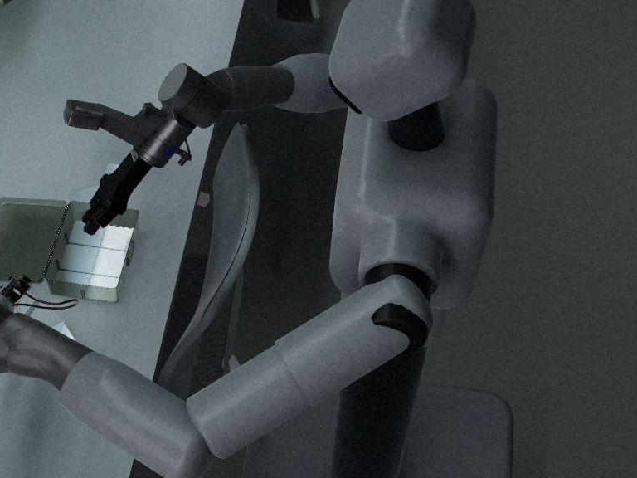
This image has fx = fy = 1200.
<question>Calculate the distance from the spot at (470, 49) to the spot at (246, 433). In feet, please. Digits only.</question>
<answer>1.7</answer>
<question>is the spot at (81, 359) closer than 10 feet to the camera</question>
<answer>Yes</answer>
<question>What depth does the camera see the spot at (166, 95) at? In feet, please. Digits only.</question>
<answer>5.8</answer>
<question>Which of these is closer to the viewer: the spot at (479, 257) or the spot at (396, 457)?</question>
<answer>spot at (479, 257)</answer>
<question>depth from camera for the spot at (464, 145)
In feet, please. Digits only.</question>
<answer>4.9</answer>
